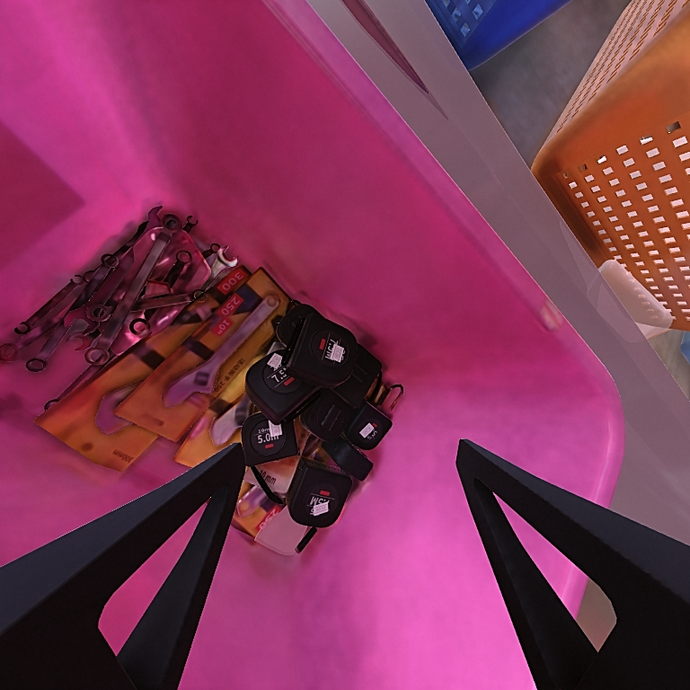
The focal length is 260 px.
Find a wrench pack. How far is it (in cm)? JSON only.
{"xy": [237, 315], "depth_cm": 36.5}
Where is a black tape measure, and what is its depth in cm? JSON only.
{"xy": [365, 421], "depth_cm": 40.4}
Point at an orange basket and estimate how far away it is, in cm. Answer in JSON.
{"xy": [656, 37], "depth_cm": 13.2}
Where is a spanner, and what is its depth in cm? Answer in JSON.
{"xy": [154, 305], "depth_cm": 32.9}
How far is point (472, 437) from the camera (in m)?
0.311
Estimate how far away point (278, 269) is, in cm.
35.0
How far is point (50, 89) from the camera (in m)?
0.189
